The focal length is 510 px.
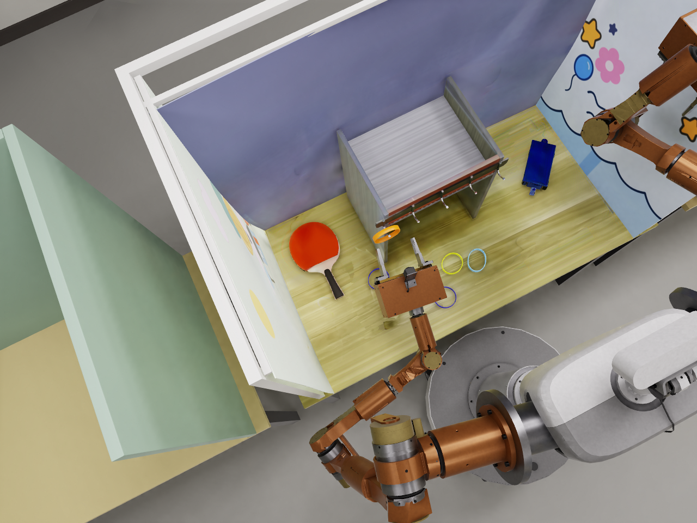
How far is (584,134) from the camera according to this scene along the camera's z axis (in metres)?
1.052

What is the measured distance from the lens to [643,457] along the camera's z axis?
204.8 centimetres

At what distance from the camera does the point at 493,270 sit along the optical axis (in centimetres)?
154.9

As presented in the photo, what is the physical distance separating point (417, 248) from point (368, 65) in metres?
0.432

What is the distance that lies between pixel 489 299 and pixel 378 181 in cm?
51.9

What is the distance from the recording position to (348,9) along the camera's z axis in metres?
0.896

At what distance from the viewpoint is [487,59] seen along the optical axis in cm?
130.8

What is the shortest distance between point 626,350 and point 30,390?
5.244 feet

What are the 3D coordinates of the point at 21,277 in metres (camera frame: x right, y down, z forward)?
(-0.816, 0.039, 1.277)

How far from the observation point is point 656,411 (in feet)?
2.734

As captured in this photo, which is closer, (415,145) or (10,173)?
(10,173)

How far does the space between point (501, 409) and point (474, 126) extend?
2.307ft

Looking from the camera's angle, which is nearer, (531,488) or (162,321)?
(162,321)

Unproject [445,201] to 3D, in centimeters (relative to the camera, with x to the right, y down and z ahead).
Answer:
(30.6, -19.1, 162.2)

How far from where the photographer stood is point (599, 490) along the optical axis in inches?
79.73

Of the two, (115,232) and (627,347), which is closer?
(627,347)

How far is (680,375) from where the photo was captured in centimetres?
72.7
